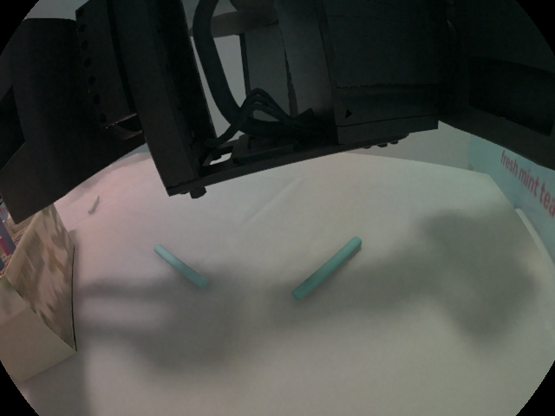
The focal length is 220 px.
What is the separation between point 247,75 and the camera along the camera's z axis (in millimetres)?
494

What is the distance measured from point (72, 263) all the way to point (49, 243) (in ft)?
0.164

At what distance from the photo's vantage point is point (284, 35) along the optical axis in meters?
0.067

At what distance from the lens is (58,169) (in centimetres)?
3.4

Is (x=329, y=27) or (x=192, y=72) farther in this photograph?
(x=192, y=72)

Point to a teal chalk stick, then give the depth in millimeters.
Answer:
[177, 262], 153 millimeters

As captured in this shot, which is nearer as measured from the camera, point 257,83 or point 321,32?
point 321,32

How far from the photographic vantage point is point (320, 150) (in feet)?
0.198

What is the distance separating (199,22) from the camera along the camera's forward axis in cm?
4.9

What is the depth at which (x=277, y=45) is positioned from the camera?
42.2 centimetres

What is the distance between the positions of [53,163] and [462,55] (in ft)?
0.398

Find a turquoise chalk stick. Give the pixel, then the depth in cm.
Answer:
(317, 276), 13.3 cm

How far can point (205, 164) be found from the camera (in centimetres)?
7.5

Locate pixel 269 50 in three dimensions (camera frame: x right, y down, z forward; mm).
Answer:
(-20, -384, 436)

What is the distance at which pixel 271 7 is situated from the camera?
0.261 metres

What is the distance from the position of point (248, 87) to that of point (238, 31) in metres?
0.168

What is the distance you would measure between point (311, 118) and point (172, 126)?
4.5 cm

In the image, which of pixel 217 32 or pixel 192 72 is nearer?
pixel 192 72

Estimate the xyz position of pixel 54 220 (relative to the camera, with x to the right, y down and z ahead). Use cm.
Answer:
(-24.3, 1.4, 14.8)
